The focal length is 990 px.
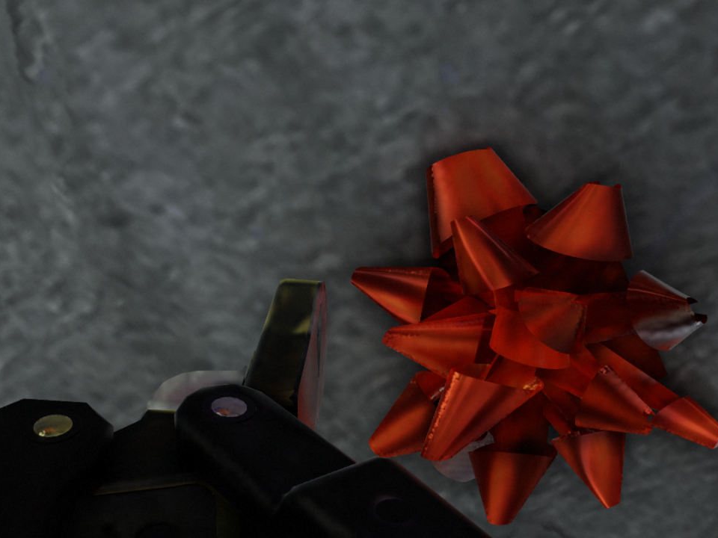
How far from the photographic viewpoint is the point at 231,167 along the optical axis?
0.184 meters

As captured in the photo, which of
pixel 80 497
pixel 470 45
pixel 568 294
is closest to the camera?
pixel 80 497

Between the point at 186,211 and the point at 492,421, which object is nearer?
the point at 492,421

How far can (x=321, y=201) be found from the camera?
0.184 m

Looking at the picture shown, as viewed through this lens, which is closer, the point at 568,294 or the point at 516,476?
the point at 568,294

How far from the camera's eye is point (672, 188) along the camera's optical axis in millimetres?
178

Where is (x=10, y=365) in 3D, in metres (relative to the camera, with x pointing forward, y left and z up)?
(0.203, 0.070, -0.019)

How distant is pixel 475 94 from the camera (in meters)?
0.174

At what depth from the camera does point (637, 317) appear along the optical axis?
0.162 m

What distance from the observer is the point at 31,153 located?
185mm

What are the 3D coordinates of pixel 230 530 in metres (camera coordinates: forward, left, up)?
(0.114, 0.015, -0.030)

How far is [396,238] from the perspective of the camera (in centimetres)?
18.6

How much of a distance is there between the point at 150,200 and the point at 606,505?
9.9 centimetres

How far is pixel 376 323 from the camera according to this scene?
19.3cm

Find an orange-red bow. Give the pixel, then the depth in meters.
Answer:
[530,316], 0.158 meters

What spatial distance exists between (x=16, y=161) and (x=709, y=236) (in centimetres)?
12.9

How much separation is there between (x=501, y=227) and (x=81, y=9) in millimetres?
84

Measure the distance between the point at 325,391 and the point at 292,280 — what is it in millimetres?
52
